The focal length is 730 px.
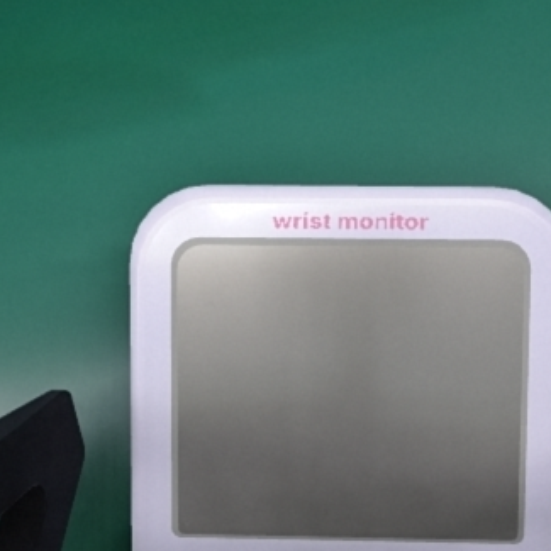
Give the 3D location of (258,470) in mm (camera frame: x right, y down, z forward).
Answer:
(-2, 31, 115)

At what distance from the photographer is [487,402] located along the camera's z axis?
4.34 inches

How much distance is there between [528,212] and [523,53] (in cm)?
5.0

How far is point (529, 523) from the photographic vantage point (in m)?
0.110

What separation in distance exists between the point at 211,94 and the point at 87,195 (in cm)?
3.2

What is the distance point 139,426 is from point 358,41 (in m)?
0.086

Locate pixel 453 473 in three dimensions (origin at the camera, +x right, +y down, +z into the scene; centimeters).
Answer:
(2.8, 3.1, 11.1)

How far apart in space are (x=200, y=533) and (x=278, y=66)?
9.0 centimetres

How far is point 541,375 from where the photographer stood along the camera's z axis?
0.359 feet

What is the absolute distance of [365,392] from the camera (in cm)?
11.2

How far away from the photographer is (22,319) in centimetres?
14.9

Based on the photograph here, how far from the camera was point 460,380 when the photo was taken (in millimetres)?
111

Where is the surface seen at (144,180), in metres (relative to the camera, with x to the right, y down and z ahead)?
(-0.026, -0.019, 0.149)

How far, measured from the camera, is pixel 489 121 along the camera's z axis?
0.468ft

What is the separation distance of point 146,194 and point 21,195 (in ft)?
0.083

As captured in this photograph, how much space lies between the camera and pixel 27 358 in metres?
0.148

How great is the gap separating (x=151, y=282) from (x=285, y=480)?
3.7 centimetres

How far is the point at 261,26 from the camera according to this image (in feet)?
0.491
